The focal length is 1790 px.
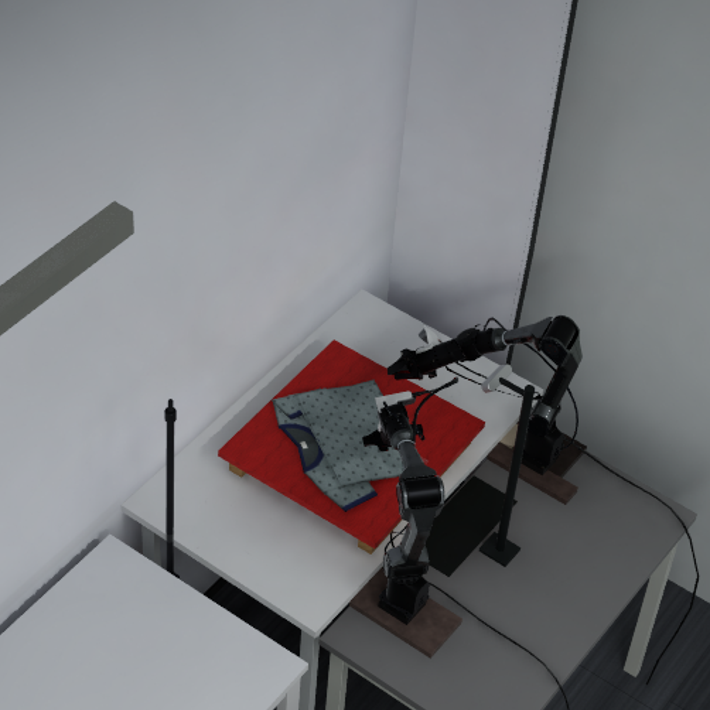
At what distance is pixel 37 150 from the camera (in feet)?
11.19

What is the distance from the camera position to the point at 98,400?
159.95 inches

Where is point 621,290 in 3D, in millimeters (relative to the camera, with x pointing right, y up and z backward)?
(701, 169, -4703)

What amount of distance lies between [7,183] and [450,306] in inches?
74.33

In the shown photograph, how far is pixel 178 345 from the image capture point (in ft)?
13.96

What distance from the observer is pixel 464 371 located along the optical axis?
15.691 feet

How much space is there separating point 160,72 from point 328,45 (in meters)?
0.65

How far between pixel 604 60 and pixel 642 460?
126.6 cm

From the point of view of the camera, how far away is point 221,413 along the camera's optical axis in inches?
181.97

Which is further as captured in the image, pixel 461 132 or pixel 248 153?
pixel 461 132

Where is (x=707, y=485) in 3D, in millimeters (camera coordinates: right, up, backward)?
(970, -360, -4932)

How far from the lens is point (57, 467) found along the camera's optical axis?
4.05 m

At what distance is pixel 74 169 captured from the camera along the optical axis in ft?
11.62

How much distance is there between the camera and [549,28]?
422.3 cm

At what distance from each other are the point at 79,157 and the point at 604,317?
5.818ft

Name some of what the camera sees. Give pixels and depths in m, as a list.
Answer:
- board (283,466): 4.411 m

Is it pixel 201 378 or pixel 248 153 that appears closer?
pixel 248 153

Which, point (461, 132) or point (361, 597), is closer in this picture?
point (361, 597)
